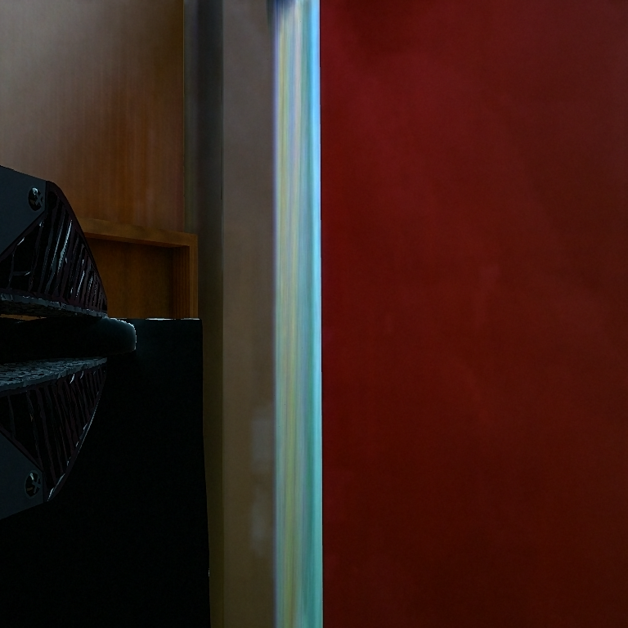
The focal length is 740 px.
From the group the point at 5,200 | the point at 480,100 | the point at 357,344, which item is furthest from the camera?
the point at 357,344

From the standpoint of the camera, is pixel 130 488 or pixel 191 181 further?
pixel 191 181

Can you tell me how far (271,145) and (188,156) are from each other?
63mm

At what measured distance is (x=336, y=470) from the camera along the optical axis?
0.501 m

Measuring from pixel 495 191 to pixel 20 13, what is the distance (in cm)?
28.5

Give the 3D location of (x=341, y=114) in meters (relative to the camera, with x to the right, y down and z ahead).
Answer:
(0.019, -0.136, 0.501)

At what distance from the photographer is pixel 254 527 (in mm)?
501

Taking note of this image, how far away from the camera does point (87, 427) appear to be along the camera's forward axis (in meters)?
0.180

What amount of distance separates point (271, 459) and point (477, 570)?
0.150 metres

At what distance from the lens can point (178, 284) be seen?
47.5cm

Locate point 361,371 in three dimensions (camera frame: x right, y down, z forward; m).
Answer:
(0.031, 0.038, 0.492)

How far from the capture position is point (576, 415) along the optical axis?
421mm

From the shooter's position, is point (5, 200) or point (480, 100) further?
point (480, 100)

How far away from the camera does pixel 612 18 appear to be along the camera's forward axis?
0.412 metres

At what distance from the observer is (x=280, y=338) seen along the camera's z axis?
0.510m

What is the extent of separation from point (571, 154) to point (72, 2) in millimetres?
299

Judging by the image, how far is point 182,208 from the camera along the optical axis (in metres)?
0.503
